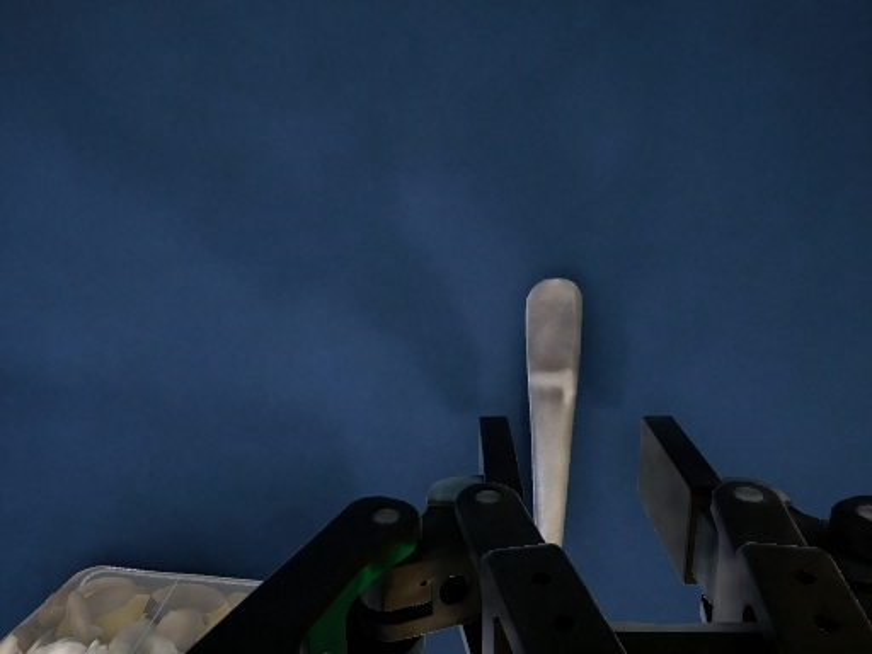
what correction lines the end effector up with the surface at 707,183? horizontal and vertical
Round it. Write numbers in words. right by three centimetres; up by six centimetres
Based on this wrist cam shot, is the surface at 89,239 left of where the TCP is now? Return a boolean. true
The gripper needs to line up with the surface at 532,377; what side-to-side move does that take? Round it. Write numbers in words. left by one centimetre
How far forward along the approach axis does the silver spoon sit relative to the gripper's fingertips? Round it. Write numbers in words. one centimetre
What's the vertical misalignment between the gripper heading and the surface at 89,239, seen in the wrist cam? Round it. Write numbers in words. up by five centimetres
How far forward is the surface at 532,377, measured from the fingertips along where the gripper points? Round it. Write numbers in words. one centimetre
